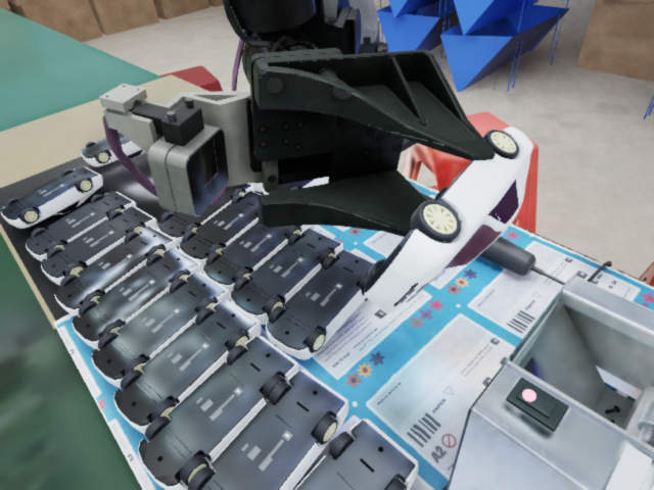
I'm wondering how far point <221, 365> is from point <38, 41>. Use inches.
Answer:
Approximately 61.1 inches
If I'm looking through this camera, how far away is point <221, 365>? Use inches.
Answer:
Approximately 13.8 inches
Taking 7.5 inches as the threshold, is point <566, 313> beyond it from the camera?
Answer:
Yes
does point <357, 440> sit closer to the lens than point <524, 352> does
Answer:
No
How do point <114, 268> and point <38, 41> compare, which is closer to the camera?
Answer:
Point <114, 268>
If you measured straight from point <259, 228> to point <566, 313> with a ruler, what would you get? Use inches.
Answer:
Approximately 12.8 inches
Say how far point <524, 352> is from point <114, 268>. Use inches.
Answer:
Approximately 15.9 inches
